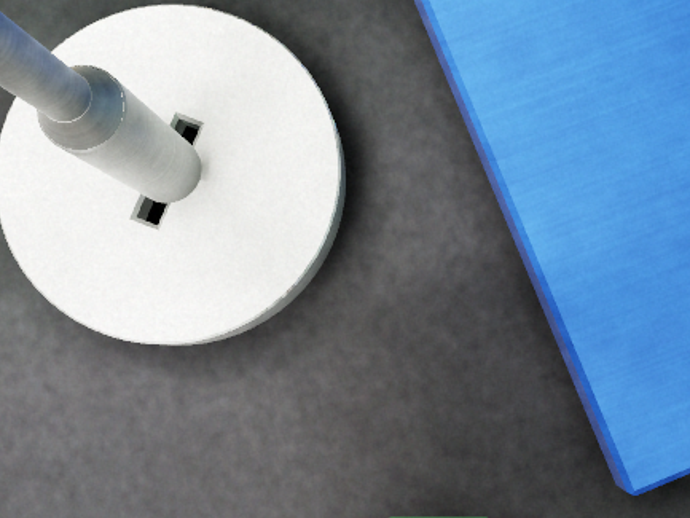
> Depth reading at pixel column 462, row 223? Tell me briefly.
Roughly 16.2 centimetres from the viewpoint.
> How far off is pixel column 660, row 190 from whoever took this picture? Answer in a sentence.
The camera is 14.6 centimetres from pixel column 660, row 190.
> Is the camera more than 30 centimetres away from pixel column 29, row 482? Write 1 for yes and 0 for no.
0
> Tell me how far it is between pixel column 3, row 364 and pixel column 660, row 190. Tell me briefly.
Straight line: 11.3 centimetres.
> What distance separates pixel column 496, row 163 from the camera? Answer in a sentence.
That's 14.9 centimetres.
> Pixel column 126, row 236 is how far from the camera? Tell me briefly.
Roughly 15.6 centimetres.
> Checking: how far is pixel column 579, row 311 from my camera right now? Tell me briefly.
14.5 centimetres.
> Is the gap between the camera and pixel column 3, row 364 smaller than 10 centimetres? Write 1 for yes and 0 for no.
0
